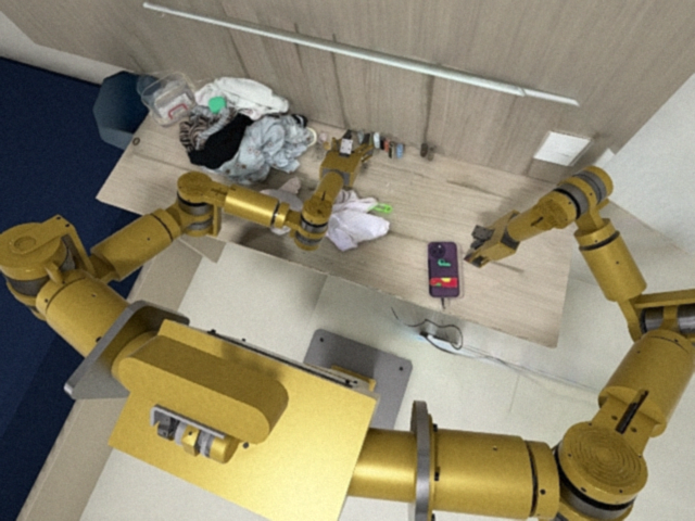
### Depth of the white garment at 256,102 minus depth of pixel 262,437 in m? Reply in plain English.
0.85 metres, approximately.

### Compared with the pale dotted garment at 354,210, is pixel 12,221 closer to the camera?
no

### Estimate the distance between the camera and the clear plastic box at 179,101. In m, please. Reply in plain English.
Its depth is about 1.33 metres.

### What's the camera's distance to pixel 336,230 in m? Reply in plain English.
Estimated at 1.18 metres.

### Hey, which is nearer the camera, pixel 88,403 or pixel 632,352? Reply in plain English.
Pixel 632,352 is closer.

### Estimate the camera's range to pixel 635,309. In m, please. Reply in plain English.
0.74 metres.

